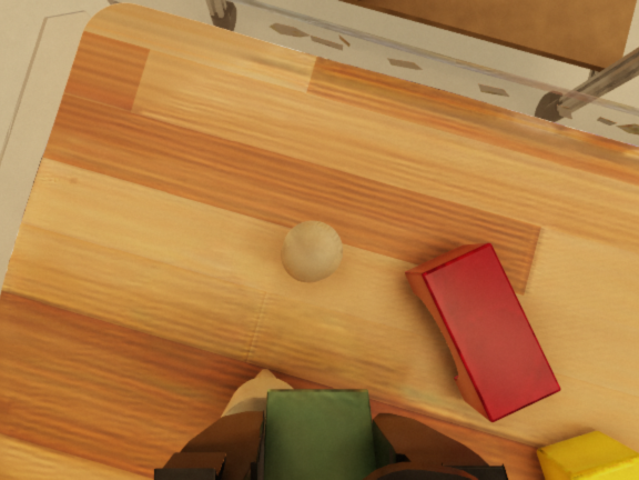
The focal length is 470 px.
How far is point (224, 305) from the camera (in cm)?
20.6
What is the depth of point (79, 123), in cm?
21.1
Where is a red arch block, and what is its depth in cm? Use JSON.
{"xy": [516, 382], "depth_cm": 17.5}
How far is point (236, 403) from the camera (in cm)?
14.9
